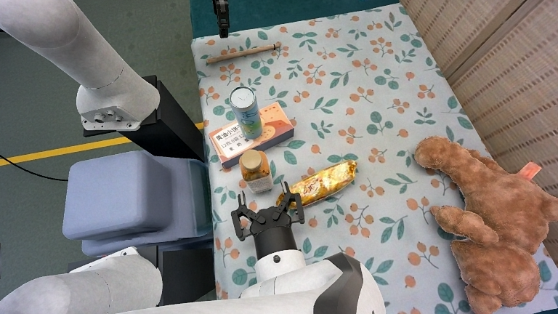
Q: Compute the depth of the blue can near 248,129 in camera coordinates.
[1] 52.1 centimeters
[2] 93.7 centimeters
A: [1]
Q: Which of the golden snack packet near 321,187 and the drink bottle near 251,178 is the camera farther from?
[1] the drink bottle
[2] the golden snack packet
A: [2]
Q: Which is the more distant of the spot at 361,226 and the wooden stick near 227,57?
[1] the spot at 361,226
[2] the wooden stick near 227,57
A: [2]
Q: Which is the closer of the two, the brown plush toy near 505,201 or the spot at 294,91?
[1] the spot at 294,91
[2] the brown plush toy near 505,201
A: [2]
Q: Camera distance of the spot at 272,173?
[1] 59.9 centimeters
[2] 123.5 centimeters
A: [1]
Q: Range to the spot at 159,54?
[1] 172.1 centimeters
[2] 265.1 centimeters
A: [1]
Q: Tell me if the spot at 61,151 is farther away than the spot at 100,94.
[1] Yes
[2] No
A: [1]
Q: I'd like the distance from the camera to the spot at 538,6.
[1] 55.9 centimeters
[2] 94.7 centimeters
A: [1]
